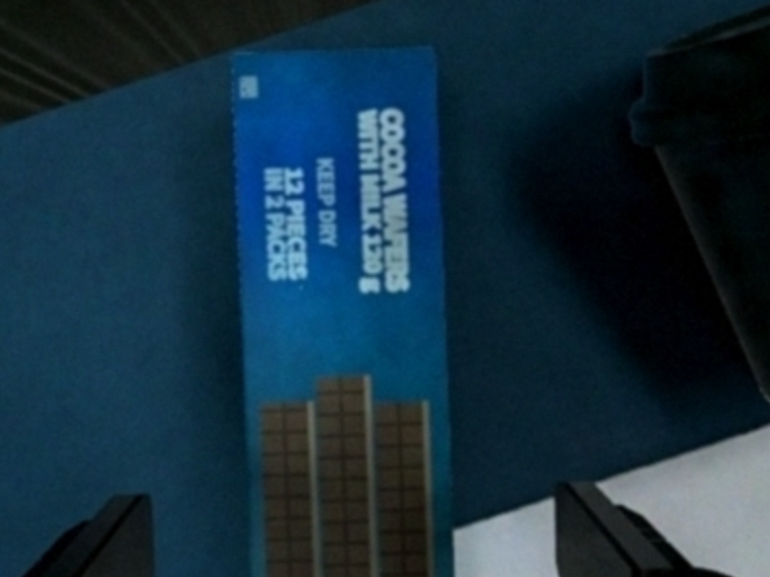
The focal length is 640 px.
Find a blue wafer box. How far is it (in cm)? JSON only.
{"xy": [371, 211], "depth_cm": 16.1}
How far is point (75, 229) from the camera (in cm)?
21.2
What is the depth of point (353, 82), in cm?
16.1
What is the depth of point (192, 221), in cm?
21.2
